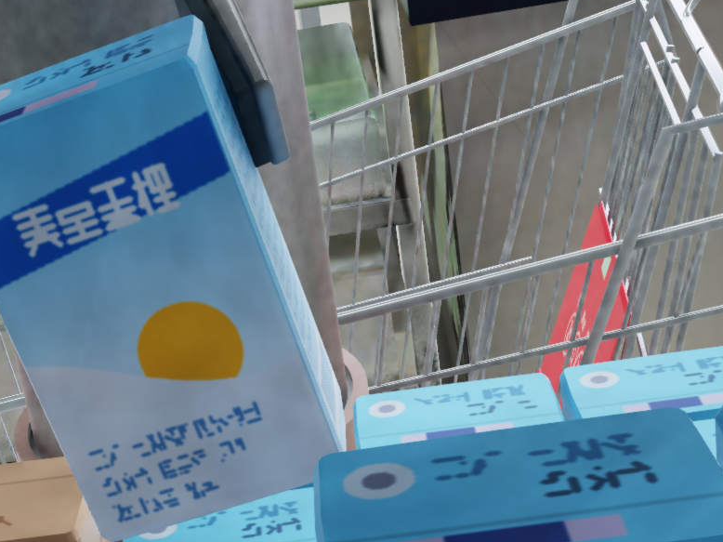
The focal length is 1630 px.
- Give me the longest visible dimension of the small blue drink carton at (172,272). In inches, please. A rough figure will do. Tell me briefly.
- Around 4 inches, longest side.
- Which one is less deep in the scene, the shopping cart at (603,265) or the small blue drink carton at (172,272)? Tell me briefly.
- The small blue drink carton is the nearer one.
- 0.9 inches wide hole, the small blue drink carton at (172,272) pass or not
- No.
